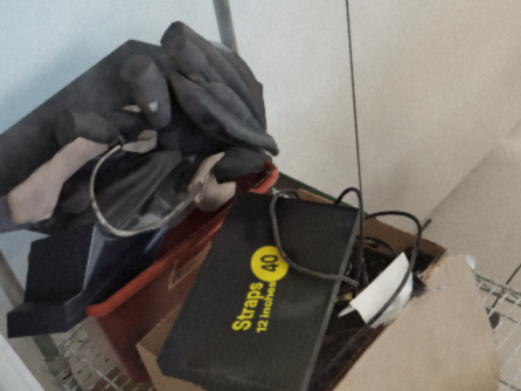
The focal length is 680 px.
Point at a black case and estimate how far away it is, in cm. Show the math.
Location: (247, 295)
Opposite edges: (195, 277), (327, 320)
Size in the image = √((327 − 195)² + (320 − 277)²) = 139 px
Real size ≈ 16.0 cm
Depth = focal length × real size ÷ size in the image = 680 × 16.0 ÷ 139 = 78.3 cm
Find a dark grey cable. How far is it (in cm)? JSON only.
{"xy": [273, 220], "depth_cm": 79.3}
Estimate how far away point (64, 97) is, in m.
0.88
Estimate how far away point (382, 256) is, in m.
0.85
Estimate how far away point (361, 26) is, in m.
1.52
